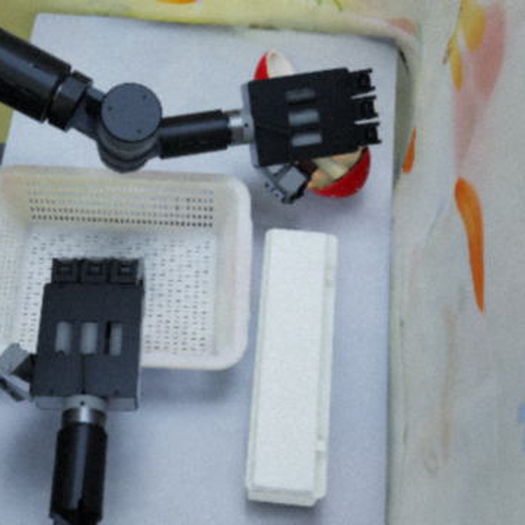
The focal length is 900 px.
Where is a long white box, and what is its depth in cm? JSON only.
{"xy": [295, 362], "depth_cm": 110.1}
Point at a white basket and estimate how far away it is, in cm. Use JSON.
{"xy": [225, 334], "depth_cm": 114.5}
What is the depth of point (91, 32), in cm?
142.6
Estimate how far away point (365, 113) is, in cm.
114.1
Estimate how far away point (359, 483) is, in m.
1.126
